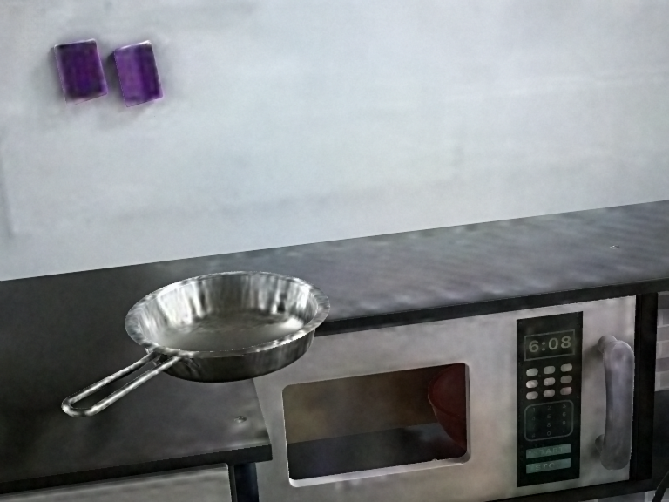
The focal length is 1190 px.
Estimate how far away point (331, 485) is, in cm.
82.8
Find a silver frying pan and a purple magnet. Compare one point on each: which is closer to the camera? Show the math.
Silver frying pan: pixel (276, 315), depth ~ 78.6 cm
Purple magnet: pixel (82, 71), depth ~ 104.4 cm
Comparison: 78.6 < 104.4
Closer: silver frying pan
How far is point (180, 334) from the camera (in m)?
0.770
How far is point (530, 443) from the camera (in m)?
0.842
